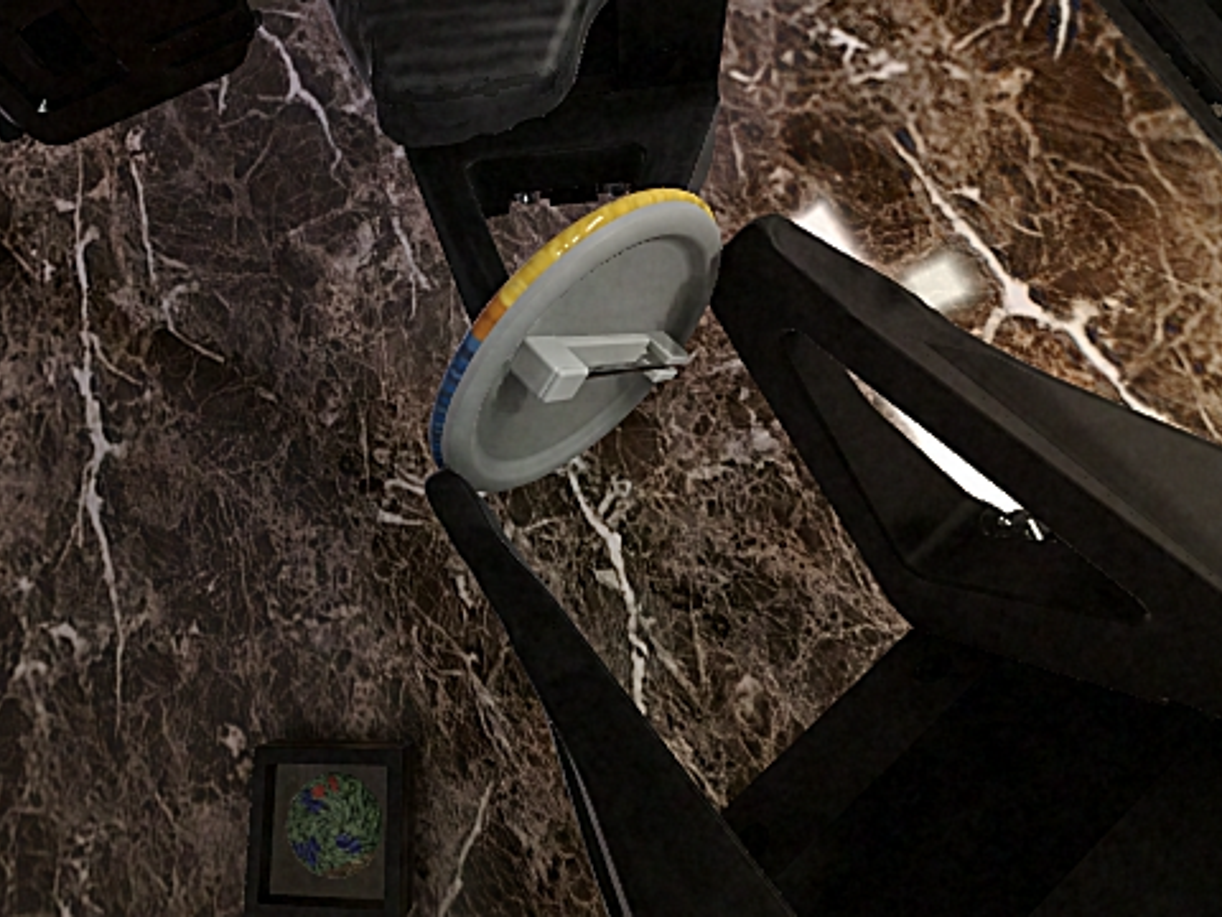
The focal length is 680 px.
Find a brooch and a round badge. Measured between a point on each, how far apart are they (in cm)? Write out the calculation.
Brooch: at (350, 829), depth ≈ 29.7 cm
Round badge: at (604, 314), depth ≈ 7.8 cm
Gap across the image ≈ 19.6 cm
Depth gap = 29.7 − 7.8 = 21.9 cm
Distance = √(gap across the image² + depth gap²) = √(19.6² + 21.9²) = 29.4 cm
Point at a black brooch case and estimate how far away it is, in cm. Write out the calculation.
Location: (367, 757)
Edge pixels: (249, 826), (414, 829)
Size in pixels = √((414 − 249)² + (829 − 826)²) = 165 px
Actual size ≈ 7.1 cm
Depth = focal length × actual size / size in pixels = 680 × 7.1 / 165 = 29.3 cm
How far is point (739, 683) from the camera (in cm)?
30.0
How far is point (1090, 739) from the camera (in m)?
0.09
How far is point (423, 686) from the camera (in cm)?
32.0
